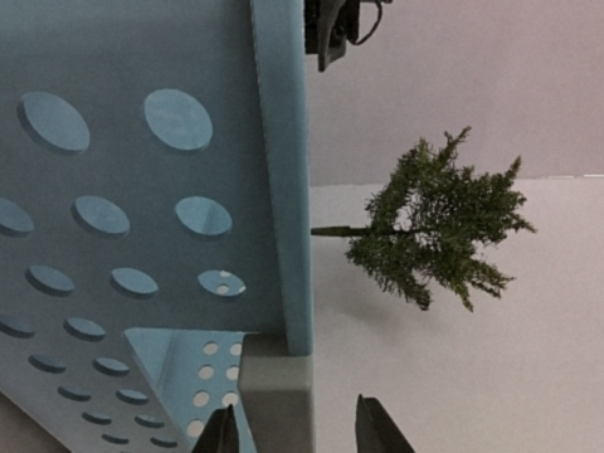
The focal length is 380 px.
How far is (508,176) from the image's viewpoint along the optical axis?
0.53 meters

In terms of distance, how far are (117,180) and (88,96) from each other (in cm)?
1.2

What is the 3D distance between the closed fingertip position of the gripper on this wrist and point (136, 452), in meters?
0.06

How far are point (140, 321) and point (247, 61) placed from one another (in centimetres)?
5.5

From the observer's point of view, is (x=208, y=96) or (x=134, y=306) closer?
(x=208, y=96)

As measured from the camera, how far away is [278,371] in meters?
0.07

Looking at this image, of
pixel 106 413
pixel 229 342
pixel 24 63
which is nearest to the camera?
pixel 24 63

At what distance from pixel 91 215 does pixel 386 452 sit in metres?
0.13

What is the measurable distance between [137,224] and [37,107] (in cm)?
9.1

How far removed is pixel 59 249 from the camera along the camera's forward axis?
6.0 cm

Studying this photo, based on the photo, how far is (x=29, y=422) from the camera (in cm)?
11.2

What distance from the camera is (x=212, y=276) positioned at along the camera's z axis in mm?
262

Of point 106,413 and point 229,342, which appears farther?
point 229,342

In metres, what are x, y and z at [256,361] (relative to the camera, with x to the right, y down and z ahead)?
(-0.008, 0.024, 0.067)

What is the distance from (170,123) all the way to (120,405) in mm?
174

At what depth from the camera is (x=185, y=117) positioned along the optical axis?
0.847 ft

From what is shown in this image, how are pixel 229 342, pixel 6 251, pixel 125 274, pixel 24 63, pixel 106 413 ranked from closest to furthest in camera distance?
pixel 24 63 < pixel 6 251 < pixel 106 413 < pixel 125 274 < pixel 229 342

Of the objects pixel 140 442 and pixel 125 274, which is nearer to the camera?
pixel 140 442

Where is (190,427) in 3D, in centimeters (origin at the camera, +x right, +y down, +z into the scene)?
(-7.7, 13.8, 25.7)

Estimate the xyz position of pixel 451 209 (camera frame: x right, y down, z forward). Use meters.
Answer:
(0.197, -0.023, 0.503)

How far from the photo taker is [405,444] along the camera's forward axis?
74 mm

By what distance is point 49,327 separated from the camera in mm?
76

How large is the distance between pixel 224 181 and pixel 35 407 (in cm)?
10.0

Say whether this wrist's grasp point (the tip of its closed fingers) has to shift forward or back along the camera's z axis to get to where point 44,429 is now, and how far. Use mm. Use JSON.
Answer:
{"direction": "forward", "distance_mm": 24}

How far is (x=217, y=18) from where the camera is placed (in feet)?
0.12

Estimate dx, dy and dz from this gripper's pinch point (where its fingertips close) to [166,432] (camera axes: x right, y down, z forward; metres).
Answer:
(-0.038, 0.011, 0.014)

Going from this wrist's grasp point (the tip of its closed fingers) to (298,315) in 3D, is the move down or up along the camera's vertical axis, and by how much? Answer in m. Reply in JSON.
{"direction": "up", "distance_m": 0.035}
